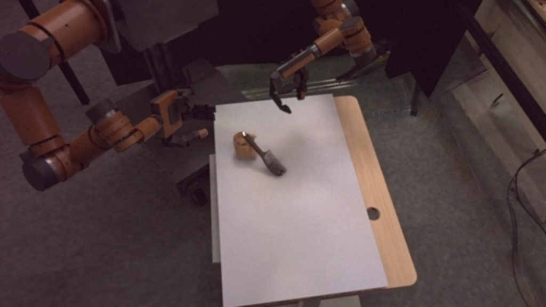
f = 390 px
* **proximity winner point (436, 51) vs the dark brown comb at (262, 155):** The dark brown comb at (262, 155).
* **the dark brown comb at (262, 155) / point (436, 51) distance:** 1.38 metres.
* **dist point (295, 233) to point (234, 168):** 0.33 metres.
